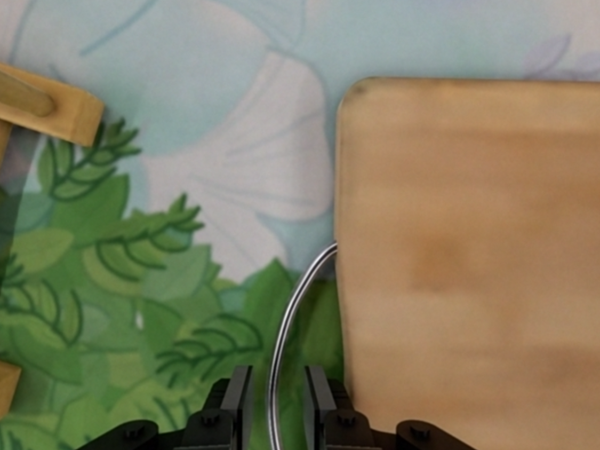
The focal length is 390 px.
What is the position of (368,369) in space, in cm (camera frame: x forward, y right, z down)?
(14.5, 2.5, 5.4)

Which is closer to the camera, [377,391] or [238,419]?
[238,419]

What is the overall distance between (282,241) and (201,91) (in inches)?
2.75

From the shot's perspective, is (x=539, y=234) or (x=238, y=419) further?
(x=539, y=234)

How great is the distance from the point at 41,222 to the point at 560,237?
0.20 m

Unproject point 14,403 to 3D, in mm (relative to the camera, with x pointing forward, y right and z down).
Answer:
(155, -118, 73)

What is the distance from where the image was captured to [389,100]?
14.3 centimetres

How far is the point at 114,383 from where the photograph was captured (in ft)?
0.51

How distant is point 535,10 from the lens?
155mm

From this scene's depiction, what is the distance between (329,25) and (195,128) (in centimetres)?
6.9

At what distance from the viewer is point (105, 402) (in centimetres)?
15.7

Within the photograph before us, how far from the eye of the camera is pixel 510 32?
0.16 meters

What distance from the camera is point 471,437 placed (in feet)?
0.48

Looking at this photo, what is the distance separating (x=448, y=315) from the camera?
14.6 centimetres

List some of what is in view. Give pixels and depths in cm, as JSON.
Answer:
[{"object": "wooden rack", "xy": [31, 106], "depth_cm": 12.6}]

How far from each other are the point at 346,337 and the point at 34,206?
134 mm

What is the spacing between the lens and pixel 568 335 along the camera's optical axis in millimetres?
148
